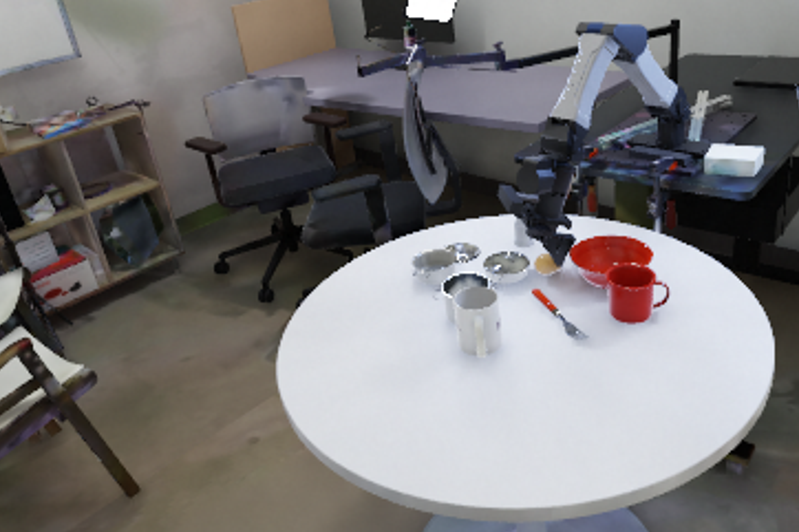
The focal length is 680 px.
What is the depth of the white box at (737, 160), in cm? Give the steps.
Physical size ≈ 12.5 cm
Edges: (704, 158), (763, 162)
Apparent size = √((763 − 704)² + (162 − 158)²) = 59 px
Depth = focal length × physical size ÷ apparent size = 680 × 12.5 ÷ 59 = 144.1 cm
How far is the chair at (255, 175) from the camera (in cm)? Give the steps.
Physical size ≈ 56.1 cm
Edges: (187, 139), (307, 202)
Apparent size = √((307 − 187)² + (202 − 139)²) = 136 px
Depth = focal length × physical size ÷ apparent size = 680 × 56.1 ÷ 136 = 280.5 cm
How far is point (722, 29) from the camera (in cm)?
249.4
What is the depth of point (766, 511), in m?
1.704
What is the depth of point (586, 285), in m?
1.384
